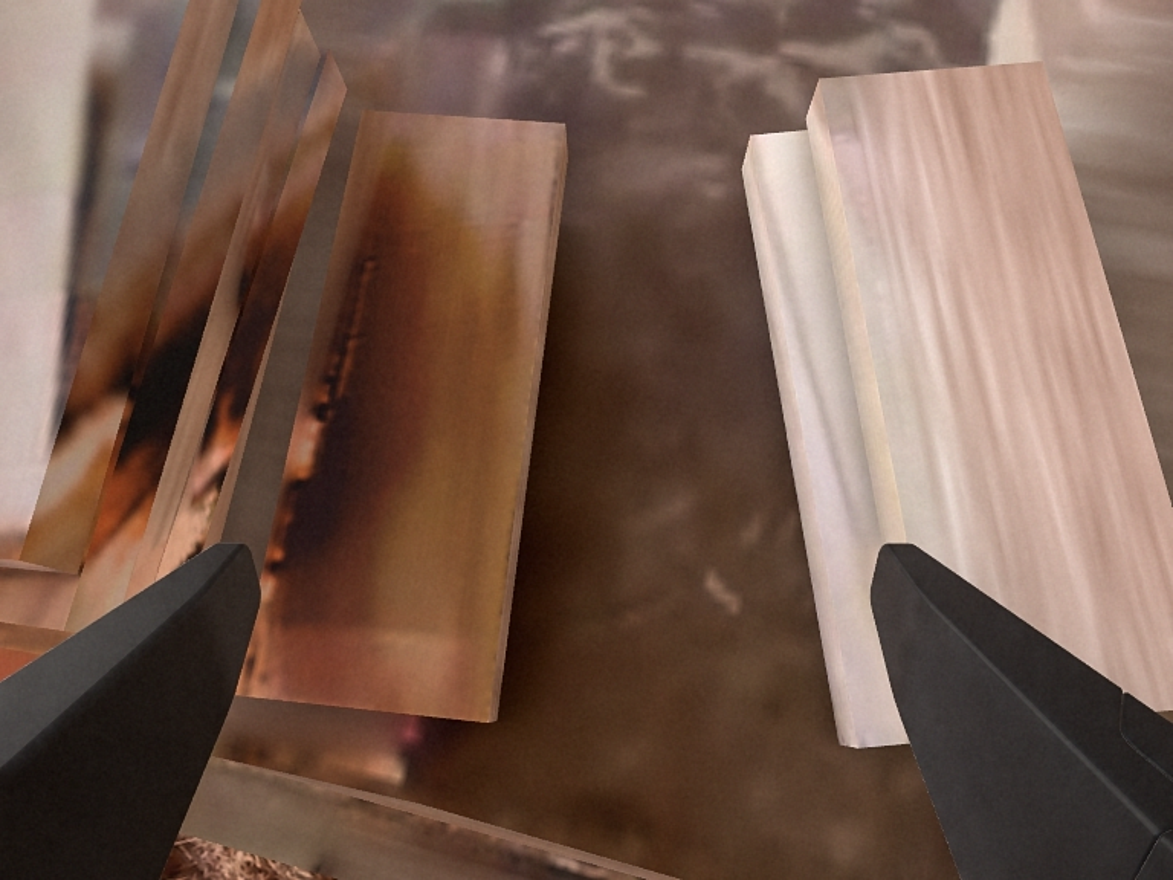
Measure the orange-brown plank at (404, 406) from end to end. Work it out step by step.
Real span ~ 19.7 cm
Opposite edges: (366, 708), (441, 114)
Apparent span = sqrt((441 - 366)**2 + (708 - 114)**2) = 599 px
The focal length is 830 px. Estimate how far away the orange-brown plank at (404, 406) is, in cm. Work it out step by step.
Depth = focal length * real span / apparent span = 830 * 19.7 / 599 = 27.3 cm
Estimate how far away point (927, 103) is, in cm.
26.3
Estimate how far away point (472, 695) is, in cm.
23.2
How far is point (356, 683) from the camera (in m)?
0.233
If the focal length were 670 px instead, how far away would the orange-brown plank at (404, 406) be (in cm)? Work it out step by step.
Depth = focal length * real span / apparent span = 670 * 19.7 / 599 = 22.0 cm
